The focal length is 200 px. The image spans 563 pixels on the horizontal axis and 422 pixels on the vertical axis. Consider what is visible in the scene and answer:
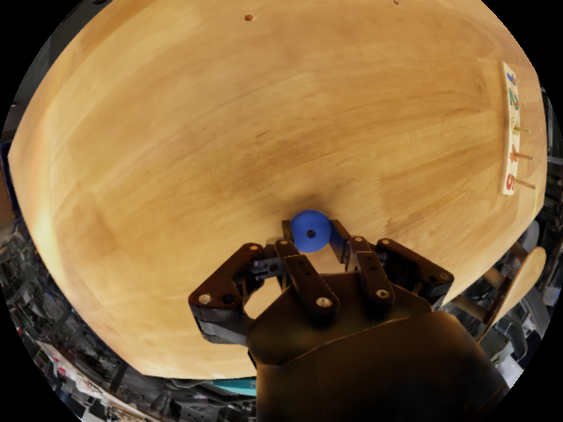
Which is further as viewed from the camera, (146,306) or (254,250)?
(146,306)

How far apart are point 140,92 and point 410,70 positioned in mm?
254

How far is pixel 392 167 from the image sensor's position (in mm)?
162

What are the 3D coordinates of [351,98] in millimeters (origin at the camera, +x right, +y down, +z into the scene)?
(58, -93, 142)

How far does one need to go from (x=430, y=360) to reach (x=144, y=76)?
23.7 cm

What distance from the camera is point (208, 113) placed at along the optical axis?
0.141 m

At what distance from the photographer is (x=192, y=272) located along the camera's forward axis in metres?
0.188

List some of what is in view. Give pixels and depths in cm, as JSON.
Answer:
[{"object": "stool", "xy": [476, 313], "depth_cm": 35.7}, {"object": "blue disk", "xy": [319, 225], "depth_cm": 16.1}]

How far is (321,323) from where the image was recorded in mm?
66

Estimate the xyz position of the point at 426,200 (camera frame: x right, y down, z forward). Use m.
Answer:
(0.155, -0.012, 0.175)

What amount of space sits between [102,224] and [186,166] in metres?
0.138

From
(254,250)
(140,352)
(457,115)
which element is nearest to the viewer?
(254,250)

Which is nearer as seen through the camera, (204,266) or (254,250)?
(254,250)

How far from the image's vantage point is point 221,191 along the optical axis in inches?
6.39

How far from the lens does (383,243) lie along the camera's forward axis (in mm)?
119

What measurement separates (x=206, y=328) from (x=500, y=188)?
39.1 centimetres

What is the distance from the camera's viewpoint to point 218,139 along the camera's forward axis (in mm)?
148

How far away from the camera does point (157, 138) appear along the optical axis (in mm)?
143
